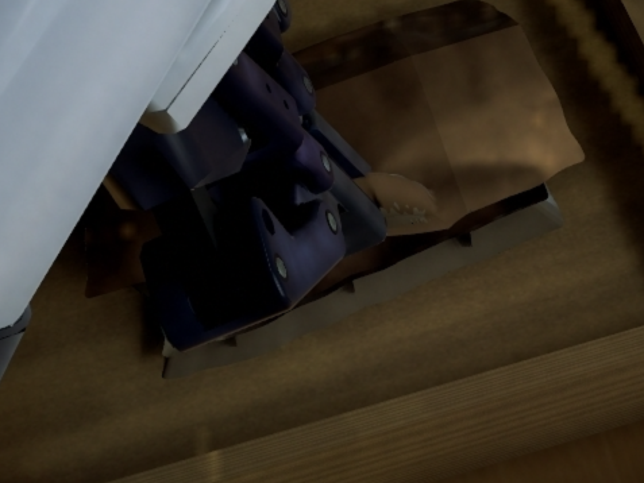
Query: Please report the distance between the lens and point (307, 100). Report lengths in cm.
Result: 61.0
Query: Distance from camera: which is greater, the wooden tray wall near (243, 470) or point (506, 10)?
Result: point (506, 10)
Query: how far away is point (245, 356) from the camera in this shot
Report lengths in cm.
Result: 65.2
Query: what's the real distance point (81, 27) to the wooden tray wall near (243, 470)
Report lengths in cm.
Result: 28.8
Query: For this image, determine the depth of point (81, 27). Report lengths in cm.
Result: 33.4
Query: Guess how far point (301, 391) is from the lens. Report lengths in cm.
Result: 64.5
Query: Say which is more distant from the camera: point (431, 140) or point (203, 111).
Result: point (431, 140)
